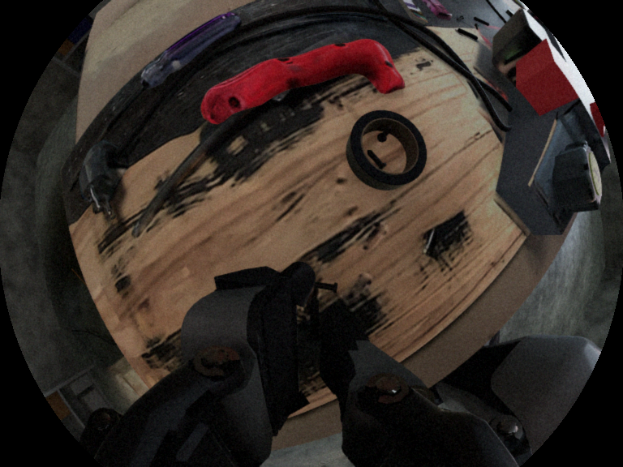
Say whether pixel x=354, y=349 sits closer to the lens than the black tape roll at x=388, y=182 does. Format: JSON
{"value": true}
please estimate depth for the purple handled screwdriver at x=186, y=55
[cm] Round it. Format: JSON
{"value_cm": 11}
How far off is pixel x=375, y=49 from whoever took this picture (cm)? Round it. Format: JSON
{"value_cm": 11}
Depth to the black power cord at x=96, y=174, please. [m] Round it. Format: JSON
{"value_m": 0.10}
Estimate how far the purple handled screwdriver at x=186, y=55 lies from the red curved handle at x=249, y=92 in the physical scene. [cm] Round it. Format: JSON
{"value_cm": 8}
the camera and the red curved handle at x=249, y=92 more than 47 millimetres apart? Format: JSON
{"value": true}
